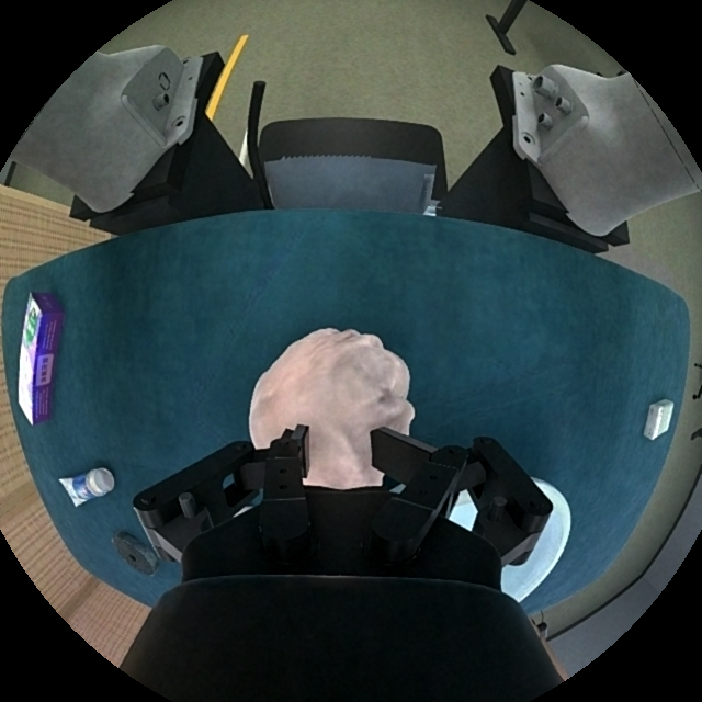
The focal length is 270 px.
> What's the z-distance of the round disc at (136, 557) from the camera?
~233 mm
> I need the actual distance from the point at (219, 496) to the round disc at (136, 557), not the on-screen one.
~411 mm
> Range to the point at (219, 496)?
~83 mm
> I'd like the distance from the camera to the point at (567, 138).
~122 mm
